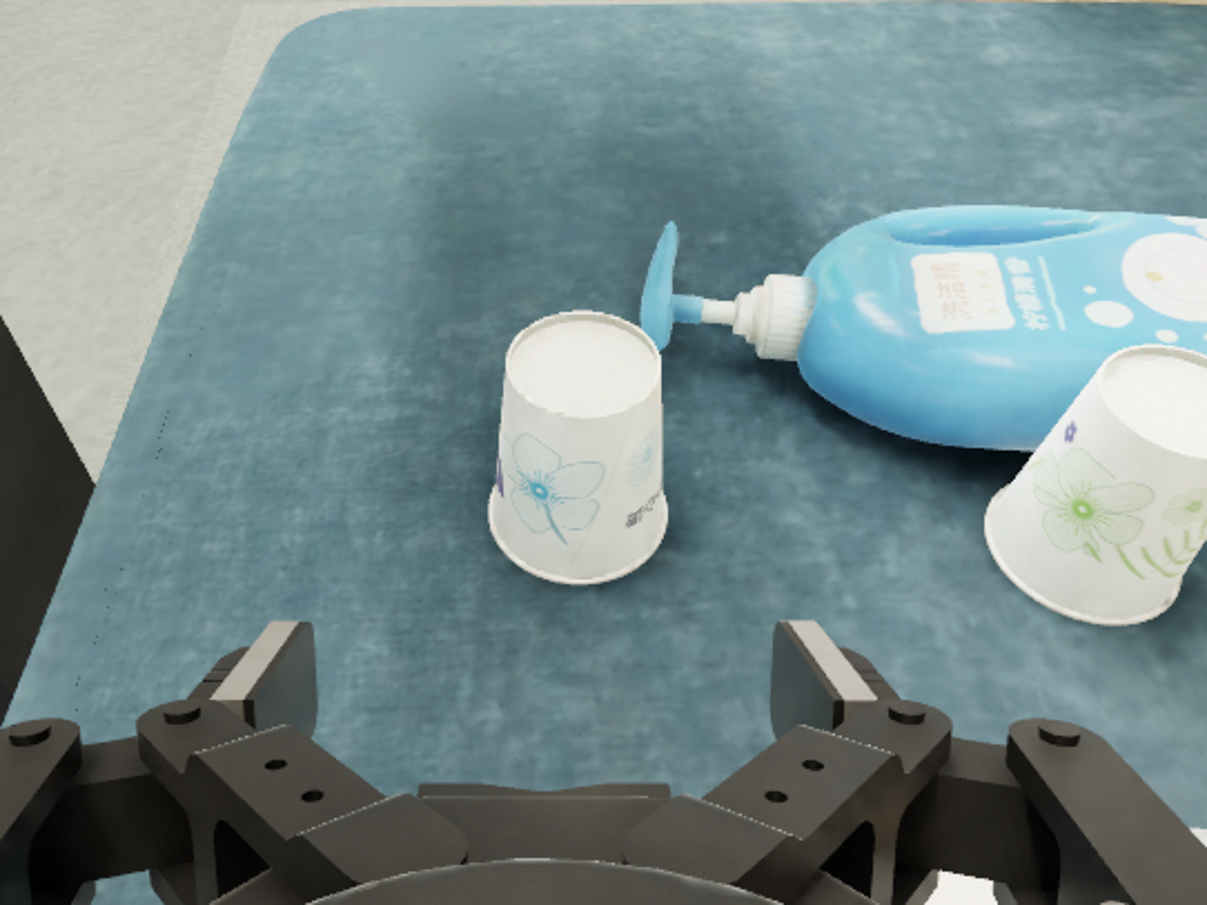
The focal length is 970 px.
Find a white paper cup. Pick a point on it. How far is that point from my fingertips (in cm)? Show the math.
Where the fingertips would meet: pixel (543, 660), depth ≈ 18.6 cm
White paper cup: pixel (564, 498), depth ≈ 33.7 cm
Forward = object depth - fingertip depth = 33.7 - 18.6 = 15.1 cm
Right of the fingertips ≈ 0.7 cm
Down from the fingertips ≈ -2.7 cm
Total distance = sqrt(forward^2 + right^2 + down^2) = sqrt(15.1^2 + 0.7^2 + (-2.7)^2) = 15.4 cm
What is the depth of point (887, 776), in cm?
11.3
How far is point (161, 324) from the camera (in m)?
0.466
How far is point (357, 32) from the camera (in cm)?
66.1
